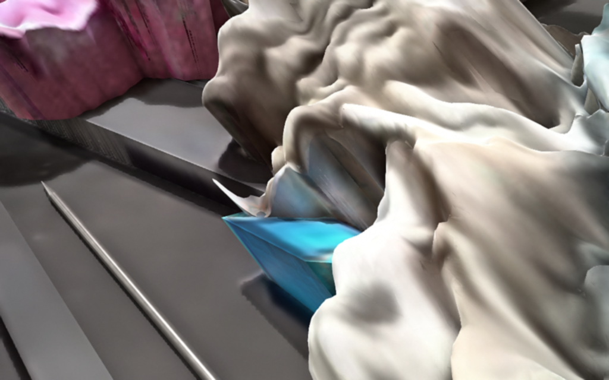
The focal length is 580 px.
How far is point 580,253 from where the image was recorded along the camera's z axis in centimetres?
13.4

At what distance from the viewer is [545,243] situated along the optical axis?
0.134 metres

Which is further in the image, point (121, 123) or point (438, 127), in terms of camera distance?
point (121, 123)

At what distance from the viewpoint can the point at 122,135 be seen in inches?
9.24

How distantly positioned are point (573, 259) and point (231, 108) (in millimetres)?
120

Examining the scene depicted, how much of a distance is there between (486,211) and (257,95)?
0.096 meters

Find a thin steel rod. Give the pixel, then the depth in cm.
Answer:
(172,331), 16.5 cm

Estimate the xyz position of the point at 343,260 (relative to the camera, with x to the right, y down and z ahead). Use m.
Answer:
(0.009, 0.017, 0.142)

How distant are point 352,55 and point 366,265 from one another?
85 millimetres

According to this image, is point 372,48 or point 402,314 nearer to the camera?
point 402,314

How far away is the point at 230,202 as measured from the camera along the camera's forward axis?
0.706 feet

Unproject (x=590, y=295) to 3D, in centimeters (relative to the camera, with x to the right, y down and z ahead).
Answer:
(6.0, 2.2, 12.2)

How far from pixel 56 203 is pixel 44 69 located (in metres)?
0.060

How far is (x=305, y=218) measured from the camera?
0.180 metres

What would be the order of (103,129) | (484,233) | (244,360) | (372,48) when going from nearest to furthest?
(484,233) < (244,360) < (372,48) < (103,129)

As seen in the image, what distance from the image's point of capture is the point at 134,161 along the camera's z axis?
23.9 centimetres

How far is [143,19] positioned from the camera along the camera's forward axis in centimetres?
26.1

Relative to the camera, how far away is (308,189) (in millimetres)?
180
